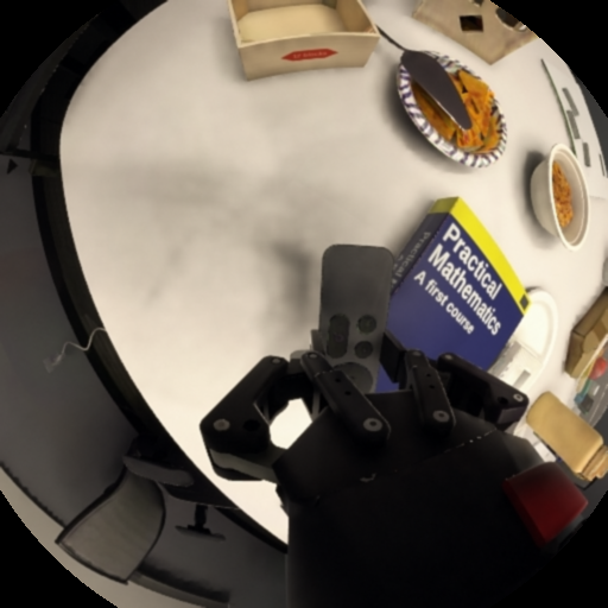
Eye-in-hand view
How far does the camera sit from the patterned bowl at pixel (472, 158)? 7.0 in
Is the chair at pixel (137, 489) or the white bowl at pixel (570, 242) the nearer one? the white bowl
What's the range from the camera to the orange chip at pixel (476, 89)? 6.0 in
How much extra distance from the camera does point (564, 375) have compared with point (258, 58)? 7.9 in
